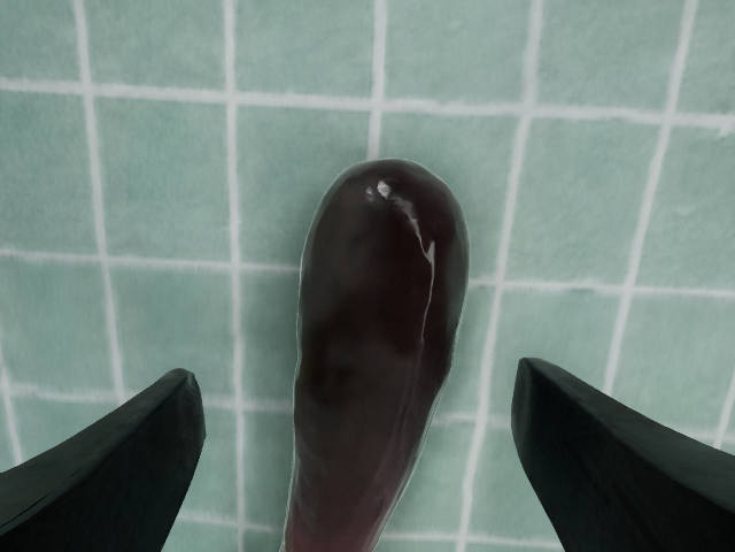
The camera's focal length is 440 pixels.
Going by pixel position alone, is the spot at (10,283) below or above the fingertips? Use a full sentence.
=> In the photo, the spot at (10,283) is above the fingertips.
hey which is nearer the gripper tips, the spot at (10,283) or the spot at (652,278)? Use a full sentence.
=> Relative to the fingertips, the closer of the spot at (10,283) and the spot at (652,278) is the spot at (652,278).
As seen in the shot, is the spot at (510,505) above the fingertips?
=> No.
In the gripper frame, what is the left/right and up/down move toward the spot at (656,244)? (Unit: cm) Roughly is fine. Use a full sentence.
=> To face the spot at (656,244) head-on, the hand should translate 8 centimeters to the right and 4 centimeters up.
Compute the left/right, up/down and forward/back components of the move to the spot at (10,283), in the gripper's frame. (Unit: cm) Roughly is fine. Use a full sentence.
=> It's 11 centimeters to the left, 2 centimeters up and 3 centimeters forward in the gripper's frame.
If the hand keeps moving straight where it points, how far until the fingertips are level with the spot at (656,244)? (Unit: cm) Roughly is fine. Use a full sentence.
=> The axial distance from the jaws to the spot at (656,244) is 2 centimeters.
